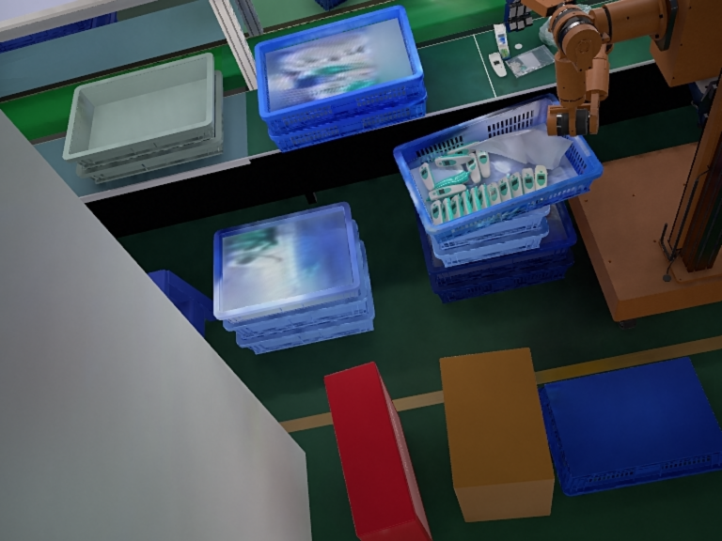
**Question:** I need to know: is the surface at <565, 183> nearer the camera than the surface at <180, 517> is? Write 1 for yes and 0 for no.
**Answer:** 0

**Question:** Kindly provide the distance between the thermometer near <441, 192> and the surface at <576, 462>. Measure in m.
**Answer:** 1.03

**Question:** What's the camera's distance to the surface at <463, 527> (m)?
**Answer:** 2.33

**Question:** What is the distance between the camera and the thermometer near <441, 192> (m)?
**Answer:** 2.37

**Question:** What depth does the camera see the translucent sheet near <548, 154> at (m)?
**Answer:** 2.37

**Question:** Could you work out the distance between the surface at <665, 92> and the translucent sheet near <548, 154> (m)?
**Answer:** 0.92

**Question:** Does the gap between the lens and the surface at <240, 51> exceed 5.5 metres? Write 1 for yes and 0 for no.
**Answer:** 0

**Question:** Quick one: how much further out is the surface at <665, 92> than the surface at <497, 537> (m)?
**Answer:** 0.61

